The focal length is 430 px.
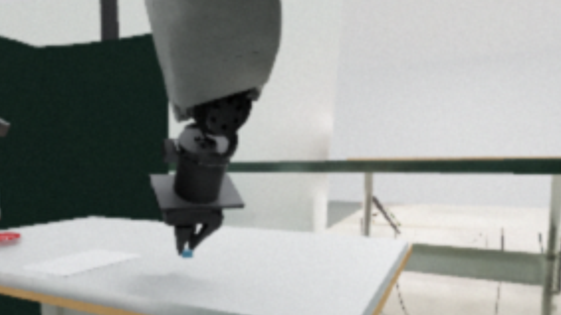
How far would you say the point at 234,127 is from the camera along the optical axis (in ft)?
1.435

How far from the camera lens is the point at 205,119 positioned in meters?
0.428

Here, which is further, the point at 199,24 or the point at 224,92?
the point at 224,92

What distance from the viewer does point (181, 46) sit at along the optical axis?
1.023ft

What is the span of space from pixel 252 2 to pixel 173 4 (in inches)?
2.16

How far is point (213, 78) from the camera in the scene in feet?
1.172

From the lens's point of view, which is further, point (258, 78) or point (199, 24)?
point (258, 78)

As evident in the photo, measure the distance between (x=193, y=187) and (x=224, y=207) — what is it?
4.8cm

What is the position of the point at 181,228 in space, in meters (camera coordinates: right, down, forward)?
(-0.122, 0.083, 0.483)

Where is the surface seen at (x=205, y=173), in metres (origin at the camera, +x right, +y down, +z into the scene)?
(-0.090, 0.018, 0.463)

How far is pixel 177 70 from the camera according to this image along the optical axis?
330 millimetres

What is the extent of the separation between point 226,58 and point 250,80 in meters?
0.050

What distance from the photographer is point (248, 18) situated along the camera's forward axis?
0.320 meters

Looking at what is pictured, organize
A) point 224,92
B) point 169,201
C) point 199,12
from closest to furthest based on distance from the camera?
point 199,12 < point 224,92 < point 169,201

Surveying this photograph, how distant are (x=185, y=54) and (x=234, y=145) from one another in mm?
140

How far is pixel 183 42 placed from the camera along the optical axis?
310 mm

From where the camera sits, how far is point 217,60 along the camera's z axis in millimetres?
339
